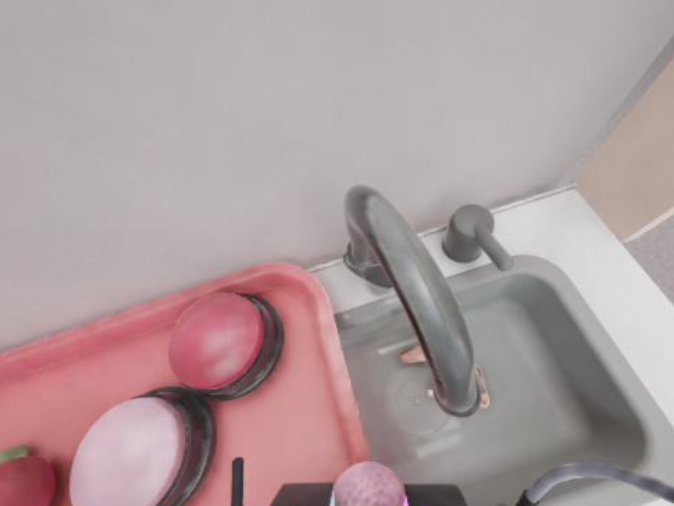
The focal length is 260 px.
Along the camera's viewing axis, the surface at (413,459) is 0.214 m out.
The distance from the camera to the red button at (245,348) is 0.194 m.
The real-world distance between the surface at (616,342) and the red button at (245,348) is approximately 0.283 m.
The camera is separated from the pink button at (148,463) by 0.167 m.
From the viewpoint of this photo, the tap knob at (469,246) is 0.209 m away.
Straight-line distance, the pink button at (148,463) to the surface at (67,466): 0.109 m.
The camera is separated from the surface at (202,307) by 0.215 m.
